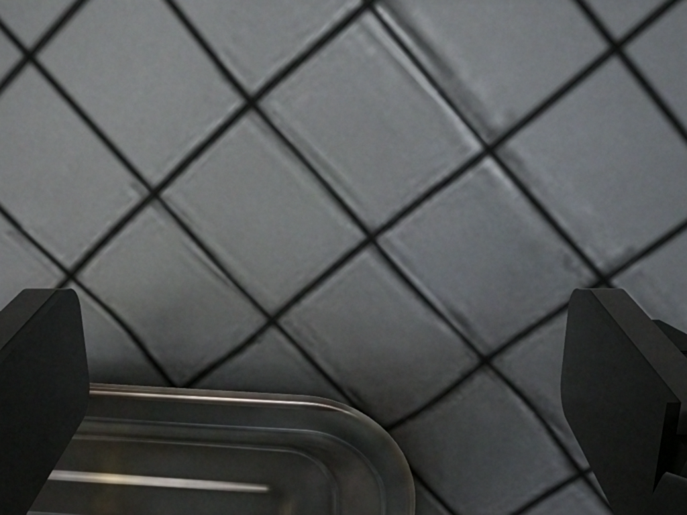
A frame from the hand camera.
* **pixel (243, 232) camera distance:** 21.6 cm
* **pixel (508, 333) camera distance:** 21.8 cm
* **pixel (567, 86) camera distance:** 19.5 cm
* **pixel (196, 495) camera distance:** 24.4 cm
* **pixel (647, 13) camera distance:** 18.7 cm
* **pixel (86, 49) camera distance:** 20.4 cm
